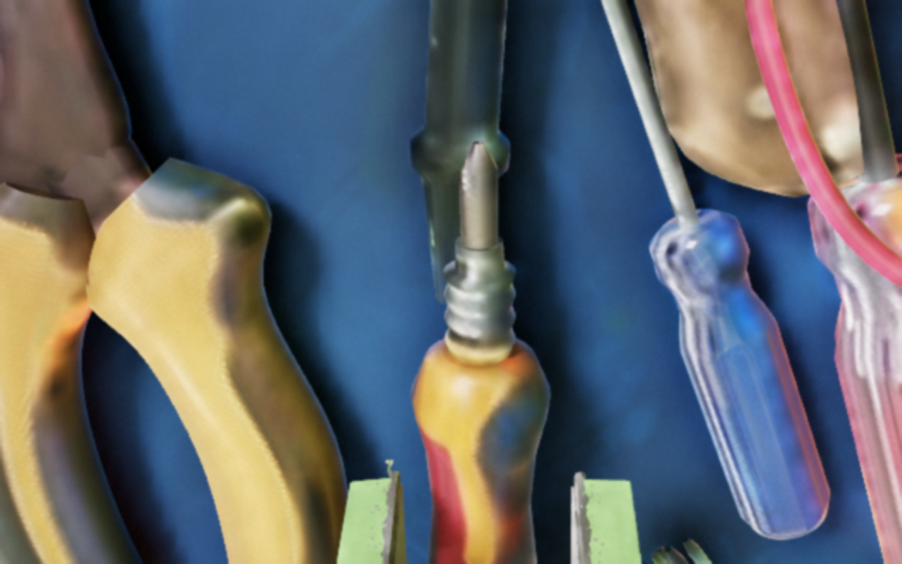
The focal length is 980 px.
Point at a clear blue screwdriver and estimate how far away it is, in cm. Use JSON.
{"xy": [733, 347], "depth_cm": 15.2}
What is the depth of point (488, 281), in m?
0.146
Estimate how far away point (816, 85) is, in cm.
13.5
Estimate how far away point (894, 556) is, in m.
0.166
